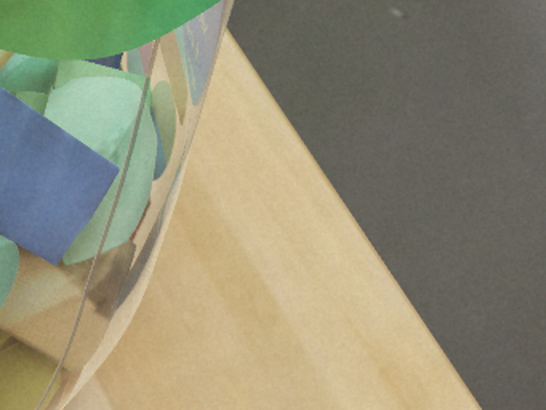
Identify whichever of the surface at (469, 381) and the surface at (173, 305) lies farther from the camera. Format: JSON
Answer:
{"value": "surface at (469, 381)"}
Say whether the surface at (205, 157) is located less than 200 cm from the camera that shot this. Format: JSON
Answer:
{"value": true}
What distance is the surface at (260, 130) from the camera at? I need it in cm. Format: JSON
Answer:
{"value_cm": 72.8}
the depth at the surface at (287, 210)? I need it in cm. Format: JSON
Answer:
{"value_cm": 69.9}
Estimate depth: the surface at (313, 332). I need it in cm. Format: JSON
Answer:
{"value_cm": 65.6}
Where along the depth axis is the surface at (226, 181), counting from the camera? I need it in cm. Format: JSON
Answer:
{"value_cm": 69.5}
